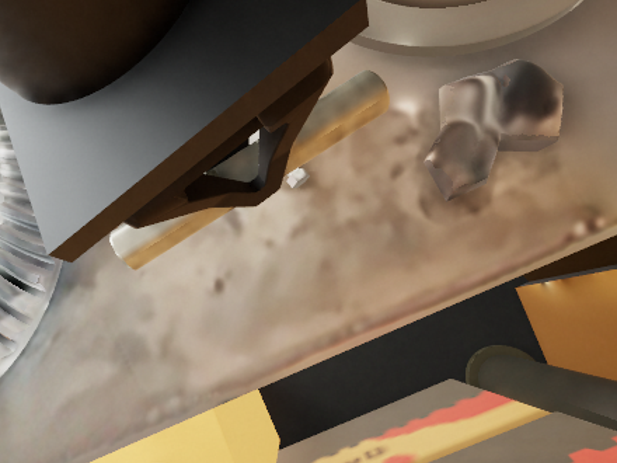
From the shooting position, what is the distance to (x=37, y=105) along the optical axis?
0.071 meters

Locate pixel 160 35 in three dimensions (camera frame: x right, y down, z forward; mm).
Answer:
(-28, -36, 67)

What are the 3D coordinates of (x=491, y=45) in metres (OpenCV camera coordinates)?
(0.100, -0.109, 0.263)

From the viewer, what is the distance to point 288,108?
0.089 meters

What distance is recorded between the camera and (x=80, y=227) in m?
0.059

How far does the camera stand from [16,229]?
0.214 meters

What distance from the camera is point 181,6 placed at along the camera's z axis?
0.068 metres

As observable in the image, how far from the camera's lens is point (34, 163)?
66mm

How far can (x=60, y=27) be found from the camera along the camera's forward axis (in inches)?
2.17

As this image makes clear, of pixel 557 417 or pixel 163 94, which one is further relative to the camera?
pixel 557 417

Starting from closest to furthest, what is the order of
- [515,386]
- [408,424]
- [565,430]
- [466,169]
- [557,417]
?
[466,169] < [565,430] < [557,417] < [408,424] < [515,386]

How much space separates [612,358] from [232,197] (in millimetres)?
810

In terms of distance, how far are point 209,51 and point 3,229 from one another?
229mm

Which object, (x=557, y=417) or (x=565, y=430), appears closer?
(x=565, y=430)

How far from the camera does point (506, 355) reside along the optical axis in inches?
35.05

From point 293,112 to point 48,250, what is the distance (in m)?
0.070

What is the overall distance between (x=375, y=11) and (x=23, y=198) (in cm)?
25.4
